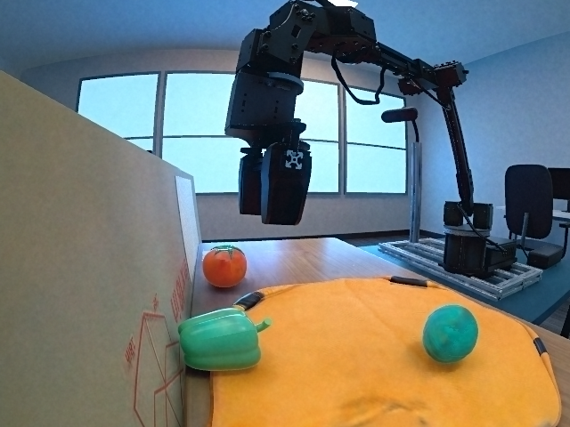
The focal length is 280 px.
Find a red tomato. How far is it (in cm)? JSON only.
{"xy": [225, 265], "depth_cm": 33.0}
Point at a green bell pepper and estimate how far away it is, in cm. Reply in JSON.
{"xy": [231, 345], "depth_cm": 16.4}
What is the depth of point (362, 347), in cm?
20.6
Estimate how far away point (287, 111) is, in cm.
19.0
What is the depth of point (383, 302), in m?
0.292
